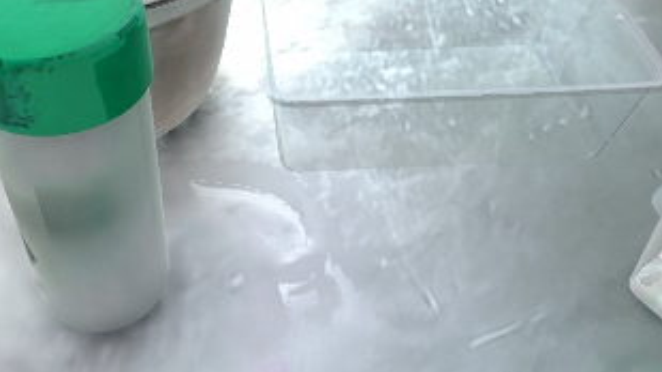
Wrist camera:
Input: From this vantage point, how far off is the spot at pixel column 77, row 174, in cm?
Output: 22.5cm
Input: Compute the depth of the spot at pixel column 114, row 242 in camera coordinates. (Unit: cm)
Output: 25.8cm
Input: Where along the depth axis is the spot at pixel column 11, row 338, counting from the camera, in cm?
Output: 29.3cm
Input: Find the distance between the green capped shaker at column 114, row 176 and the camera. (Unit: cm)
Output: 23.5cm
